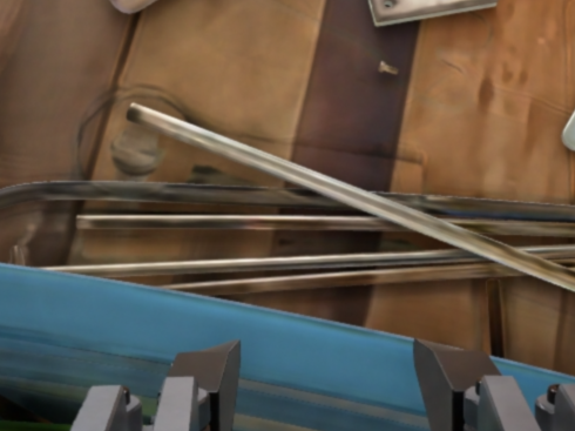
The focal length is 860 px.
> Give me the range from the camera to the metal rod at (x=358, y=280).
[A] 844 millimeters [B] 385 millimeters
B
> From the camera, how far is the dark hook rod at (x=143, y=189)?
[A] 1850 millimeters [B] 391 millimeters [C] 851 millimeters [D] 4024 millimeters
B
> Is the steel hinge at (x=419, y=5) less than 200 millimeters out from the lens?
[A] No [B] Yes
A
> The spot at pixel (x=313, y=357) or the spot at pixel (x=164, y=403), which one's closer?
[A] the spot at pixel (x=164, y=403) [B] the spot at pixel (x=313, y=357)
A
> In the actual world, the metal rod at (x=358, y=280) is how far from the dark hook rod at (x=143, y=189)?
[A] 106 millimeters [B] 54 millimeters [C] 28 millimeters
A
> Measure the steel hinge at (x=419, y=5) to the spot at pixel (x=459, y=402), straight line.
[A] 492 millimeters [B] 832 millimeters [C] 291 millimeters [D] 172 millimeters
C
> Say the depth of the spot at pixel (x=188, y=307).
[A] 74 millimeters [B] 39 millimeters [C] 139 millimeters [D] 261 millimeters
D
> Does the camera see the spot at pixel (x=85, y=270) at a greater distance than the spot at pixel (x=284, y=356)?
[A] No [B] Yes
B
